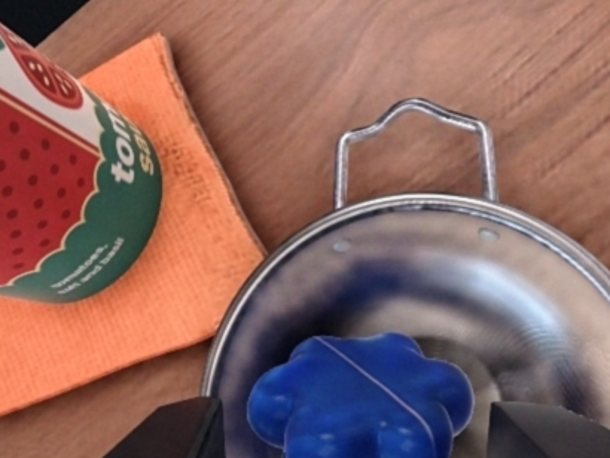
Query: Which has the larger distance to the camera, the spot at pixel (48, 298) or the blueberries at (359, 406)?
Result: the spot at pixel (48, 298)
Query: Estimate the camera's range to the spot at pixel (214, 182).
Result: 16.0cm
Query: How distant is the blueberries at (359, 406) from the spot at pixel (79, 369)?
Result: 9.4cm
Query: Report the point-to-point distance between the spot at pixel (214, 182) and the spot at pixel (15, 323).
Result: 7.6cm
Query: Tell me how far into the scene the spot at pixel (197, 156) sits, measured from the camera.
Result: 16.4cm
